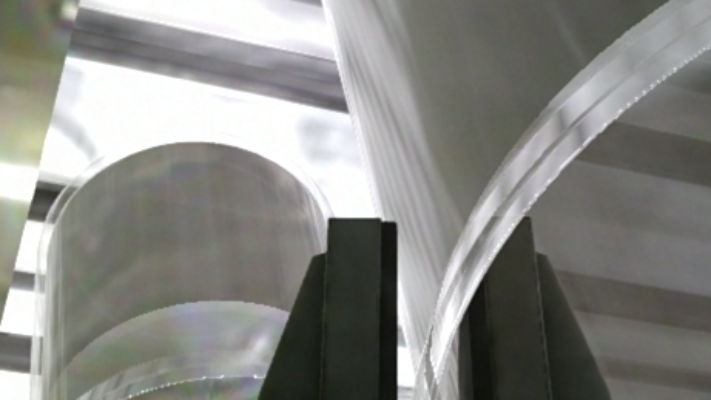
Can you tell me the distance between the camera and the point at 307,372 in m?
0.120

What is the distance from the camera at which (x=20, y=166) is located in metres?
0.285

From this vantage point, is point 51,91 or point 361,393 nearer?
point 361,393

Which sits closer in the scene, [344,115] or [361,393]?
[361,393]

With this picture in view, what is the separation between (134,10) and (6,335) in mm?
92

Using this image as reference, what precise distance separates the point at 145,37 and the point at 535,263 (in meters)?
0.173

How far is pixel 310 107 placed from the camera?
0.289 metres

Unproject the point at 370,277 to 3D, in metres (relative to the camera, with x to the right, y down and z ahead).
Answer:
(0.001, 0.007, 0.128)

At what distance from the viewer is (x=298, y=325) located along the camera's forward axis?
0.125m

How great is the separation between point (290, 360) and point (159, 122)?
170mm

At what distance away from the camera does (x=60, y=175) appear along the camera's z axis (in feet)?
0.947

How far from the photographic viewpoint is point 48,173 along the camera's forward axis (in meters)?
0.288

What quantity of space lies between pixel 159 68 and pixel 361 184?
0.165 feet

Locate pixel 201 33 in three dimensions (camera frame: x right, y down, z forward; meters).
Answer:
(-0.030, -0.032, 0.276)

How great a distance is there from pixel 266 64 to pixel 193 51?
0.050 feet

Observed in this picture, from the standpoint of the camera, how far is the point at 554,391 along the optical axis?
0.117 m

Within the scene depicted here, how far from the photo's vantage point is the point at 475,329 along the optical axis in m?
0.122

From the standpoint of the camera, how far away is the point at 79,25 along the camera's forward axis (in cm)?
28.4

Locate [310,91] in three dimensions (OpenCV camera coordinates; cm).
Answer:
(-0.9, -2.2, 29.1)

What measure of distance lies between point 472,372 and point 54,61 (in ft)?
0.573
